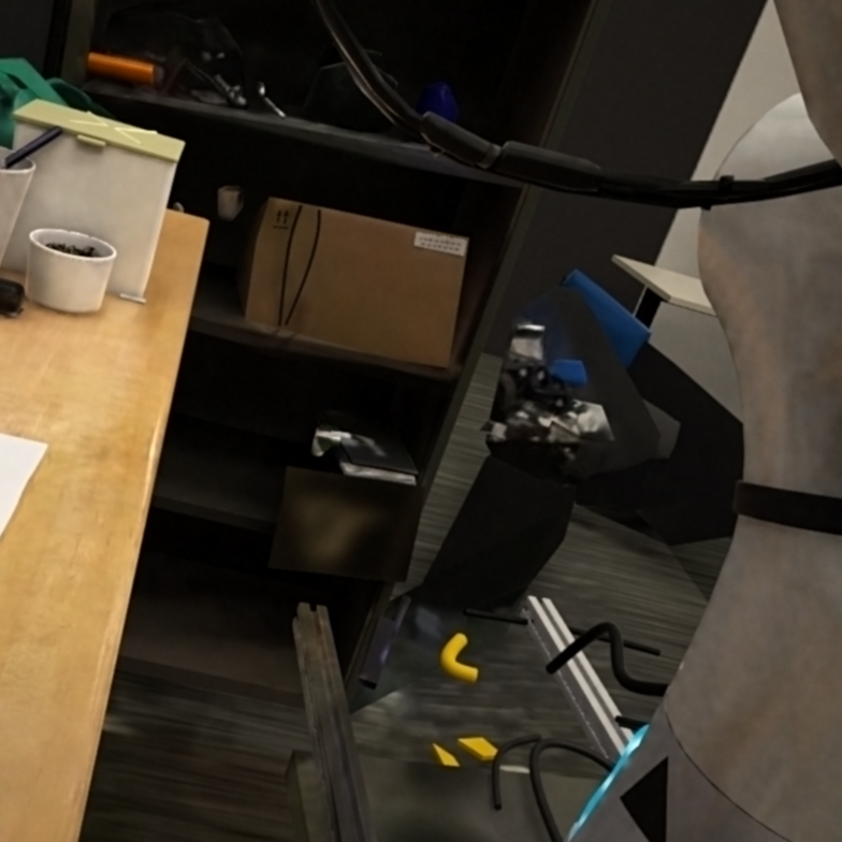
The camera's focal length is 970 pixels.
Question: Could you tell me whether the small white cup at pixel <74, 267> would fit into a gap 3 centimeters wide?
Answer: No.

